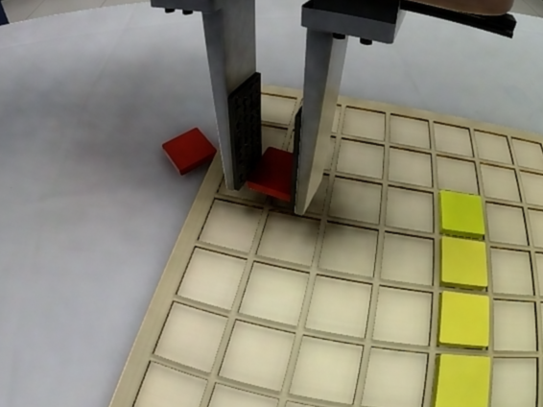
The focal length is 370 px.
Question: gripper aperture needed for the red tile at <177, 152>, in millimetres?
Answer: 26 mm

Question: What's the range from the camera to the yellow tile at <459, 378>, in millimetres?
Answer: 120 mm

